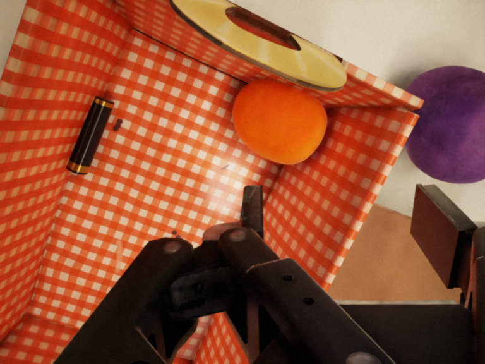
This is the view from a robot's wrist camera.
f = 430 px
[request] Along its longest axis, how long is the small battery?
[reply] about 50 millimetres
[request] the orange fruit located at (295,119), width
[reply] about 56 millimetres
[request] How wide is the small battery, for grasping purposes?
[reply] about 13 millimetres
